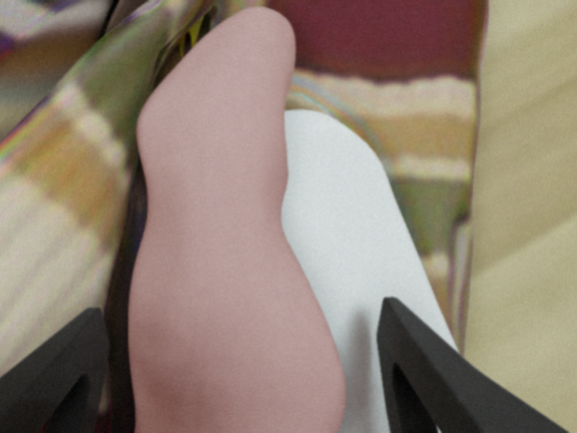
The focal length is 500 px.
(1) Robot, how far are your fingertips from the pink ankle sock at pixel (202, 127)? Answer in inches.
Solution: Distance is 1.9 inches.
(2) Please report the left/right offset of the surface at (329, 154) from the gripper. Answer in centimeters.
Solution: 2.3 centimeters right or so.
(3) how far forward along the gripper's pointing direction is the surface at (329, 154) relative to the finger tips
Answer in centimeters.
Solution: Something like 3.5 centimeters.
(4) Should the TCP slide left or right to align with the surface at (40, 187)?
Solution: Left for the surface at (40, 187).
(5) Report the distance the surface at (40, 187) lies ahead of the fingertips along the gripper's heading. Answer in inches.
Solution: 0.6 inches in the pointing direction.
